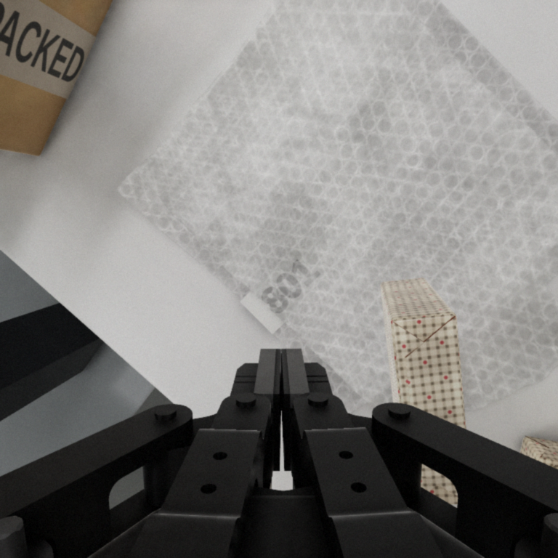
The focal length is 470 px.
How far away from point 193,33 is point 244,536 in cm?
34.0

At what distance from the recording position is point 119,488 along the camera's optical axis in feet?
4.280

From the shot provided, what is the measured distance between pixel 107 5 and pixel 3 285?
114.2 centimetres

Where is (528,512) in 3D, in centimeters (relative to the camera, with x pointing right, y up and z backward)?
(4.2, -3.9, -7.9)

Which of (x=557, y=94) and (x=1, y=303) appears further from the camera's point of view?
(x=1, y=303)

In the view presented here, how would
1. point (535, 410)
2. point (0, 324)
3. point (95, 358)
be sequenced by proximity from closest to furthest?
1. point (535, 410)
2. point (0, 324)
3. point (95, 358)

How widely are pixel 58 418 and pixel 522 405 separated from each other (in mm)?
1284

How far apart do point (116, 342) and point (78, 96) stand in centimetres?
19.1

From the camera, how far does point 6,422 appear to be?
1331 millimetres

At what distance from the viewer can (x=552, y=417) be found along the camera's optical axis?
13.05 inches

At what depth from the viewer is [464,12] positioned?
30.1cm

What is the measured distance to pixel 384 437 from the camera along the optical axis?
103 millimetres

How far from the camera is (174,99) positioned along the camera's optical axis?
34.0 centimetres

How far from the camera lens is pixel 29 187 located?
0.369 m

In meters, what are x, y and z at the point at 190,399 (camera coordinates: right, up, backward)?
(-0.071, -0.097, -0.375)

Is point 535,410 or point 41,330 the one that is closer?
point 535,410

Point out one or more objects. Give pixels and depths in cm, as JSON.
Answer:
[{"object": "beige plaid box", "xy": [407, 306], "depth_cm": 24.6}]

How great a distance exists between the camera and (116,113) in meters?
0.348
